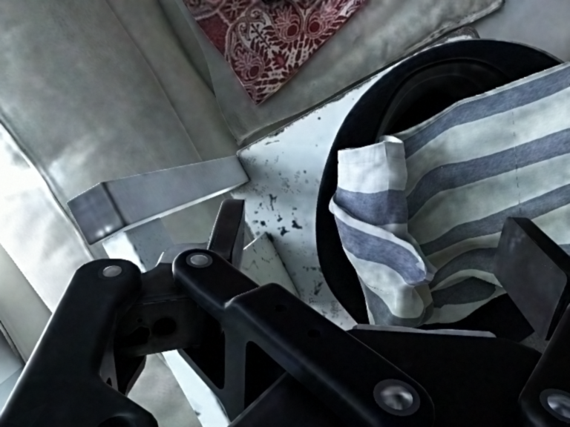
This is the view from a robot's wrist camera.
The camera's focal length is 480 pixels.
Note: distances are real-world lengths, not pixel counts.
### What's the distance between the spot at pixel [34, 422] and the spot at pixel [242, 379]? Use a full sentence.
From the spot at pixel [34, 422] to the spot at pixel [242, 379] it is 3.9 centimeters.

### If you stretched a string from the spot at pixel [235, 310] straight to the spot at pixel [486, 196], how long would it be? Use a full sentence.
The segment joining the spot at pixel [235, 310] and the spot at pixel [486, 196] has a length of 29.8 centimeters.

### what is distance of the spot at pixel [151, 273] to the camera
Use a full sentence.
The distance from the camera to the spot at pixel [151, 273] is 11.5 centimeters.

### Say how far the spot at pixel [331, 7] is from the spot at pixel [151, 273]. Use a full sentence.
From the spot at pixel [331, 7] to the spot at pixel [151, 273] it is 55.7 centimeters.

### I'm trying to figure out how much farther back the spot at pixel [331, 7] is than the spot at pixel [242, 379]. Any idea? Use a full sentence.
From the camera, the spot at pixel [331, 7] is more distant than the spot at pixel [242, 379] by 49.7 centimeters.

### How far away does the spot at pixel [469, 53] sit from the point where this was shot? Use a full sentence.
The distance from the camera to the spot at pixel [469, 53] is 31.6 centimeters.

